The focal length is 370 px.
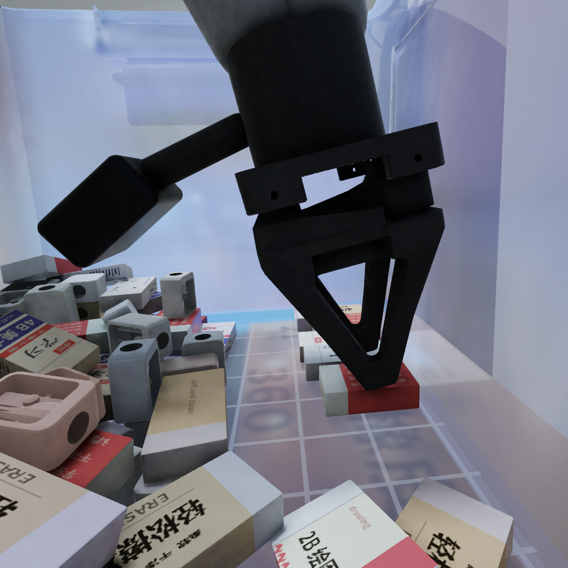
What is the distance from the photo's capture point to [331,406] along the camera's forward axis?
0.17 metres

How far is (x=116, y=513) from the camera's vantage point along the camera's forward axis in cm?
8.6

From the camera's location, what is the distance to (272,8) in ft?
0.40

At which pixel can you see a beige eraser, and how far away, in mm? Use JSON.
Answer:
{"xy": [190, 419], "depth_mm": 138}

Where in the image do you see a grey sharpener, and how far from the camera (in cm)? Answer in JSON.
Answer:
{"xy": [173, 284], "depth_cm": 24.3}

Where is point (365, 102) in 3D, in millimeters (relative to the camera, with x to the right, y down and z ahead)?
(30, -66, 128)

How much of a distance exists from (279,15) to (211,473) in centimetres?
14.9

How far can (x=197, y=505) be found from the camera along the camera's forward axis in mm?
102

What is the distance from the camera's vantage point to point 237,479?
4.31 inches

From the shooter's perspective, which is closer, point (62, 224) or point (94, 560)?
point (94, 560)

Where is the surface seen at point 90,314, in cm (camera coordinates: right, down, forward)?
(-12.0, 1.8, 25.1)

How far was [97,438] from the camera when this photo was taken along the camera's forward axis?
119 mm

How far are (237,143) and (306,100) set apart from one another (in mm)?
37

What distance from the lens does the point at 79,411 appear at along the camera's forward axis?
0.11 m

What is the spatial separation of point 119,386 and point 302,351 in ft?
0.34

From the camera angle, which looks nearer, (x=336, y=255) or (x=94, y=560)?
(x=94, y=560)

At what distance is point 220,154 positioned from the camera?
0.15m

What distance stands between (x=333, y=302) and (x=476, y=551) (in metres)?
0.11

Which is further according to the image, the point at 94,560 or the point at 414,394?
the point at 414,394
